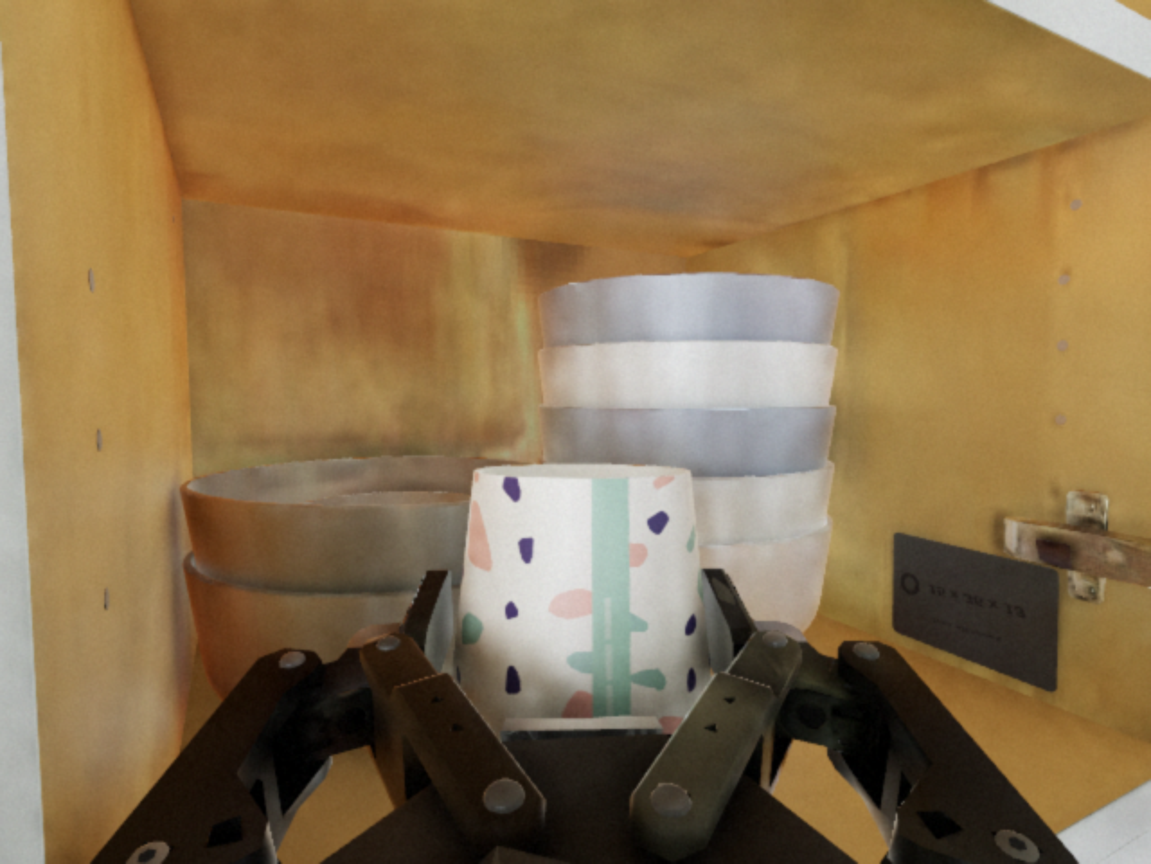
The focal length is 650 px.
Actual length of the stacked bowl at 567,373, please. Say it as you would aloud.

six inches

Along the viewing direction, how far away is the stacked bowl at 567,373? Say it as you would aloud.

thirteen inches

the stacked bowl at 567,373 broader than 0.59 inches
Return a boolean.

true

